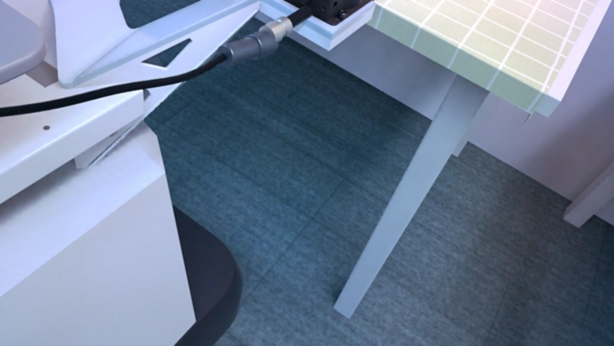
- viewer distance to the surface at [99, 307]: 61 cm
- far object the surface at [201, 180] vs the surface at [505, 90]: The surface at [201, 180]
- the surface at [348, 78] vs the surface at [333, 197] nearer: The surface at [333, 197]
- the surface at [563, 276] distance from viewpoint: 130 cm
- lens-to-surface at [234, 106] distance: 147 cm
- range the surface at [348, 78] to the surface at [563, 276]: 87 cm
